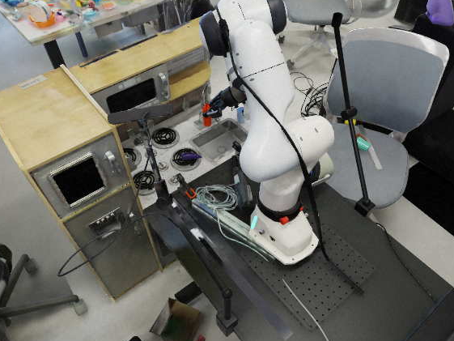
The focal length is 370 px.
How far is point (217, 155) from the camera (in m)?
1.701
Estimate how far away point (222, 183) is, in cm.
132.2
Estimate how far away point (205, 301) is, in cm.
177.8
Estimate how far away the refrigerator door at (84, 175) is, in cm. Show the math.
Actual size ≈ 25.1 cm
Opposite edges: (45, 195), (121, 157)
Apparent size = √((121 − 45)² + (195 − 157)²) = 85 px
Distance = focal length × actual size ÷ apparent size = 370 × 25.1 ÷ 85 = 109.3 cm
